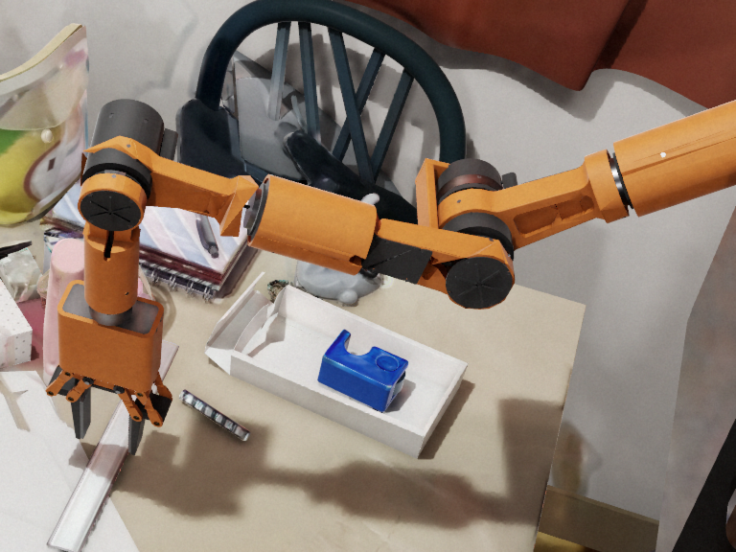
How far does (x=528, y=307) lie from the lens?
68.24 inches

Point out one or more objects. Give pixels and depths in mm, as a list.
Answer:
- blue tape dispenser (372, 372): 1540 mm
- silver ruler (103, 471): 1412 mm
- chair (384, 40): 1925 mm
- notebook (180, 271): 1634 mm
- white box (282, 333): 1618 mm

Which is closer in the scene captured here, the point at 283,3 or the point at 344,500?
the point at 344,500

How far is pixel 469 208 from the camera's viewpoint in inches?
49.29

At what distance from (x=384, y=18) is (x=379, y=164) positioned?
204mm

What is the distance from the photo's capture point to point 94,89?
222.6 centimetres

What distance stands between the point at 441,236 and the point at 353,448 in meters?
0.364

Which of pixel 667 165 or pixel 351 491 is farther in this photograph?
pixel 351 491

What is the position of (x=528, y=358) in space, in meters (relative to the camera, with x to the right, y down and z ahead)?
(0.178, 0.092, 1.663)

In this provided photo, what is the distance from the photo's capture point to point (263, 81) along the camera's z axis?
2.093 meters

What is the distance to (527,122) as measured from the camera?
81.49 inches

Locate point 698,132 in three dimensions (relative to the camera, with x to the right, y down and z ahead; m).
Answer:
(0.266, -0.115, 1.206)

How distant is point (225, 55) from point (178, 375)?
0.606 metres

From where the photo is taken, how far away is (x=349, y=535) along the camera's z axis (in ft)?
4.656

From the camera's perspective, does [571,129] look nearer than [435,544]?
No

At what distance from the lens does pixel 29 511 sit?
136.6 cm

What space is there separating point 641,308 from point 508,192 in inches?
38.83

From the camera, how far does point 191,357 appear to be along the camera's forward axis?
1.565 m
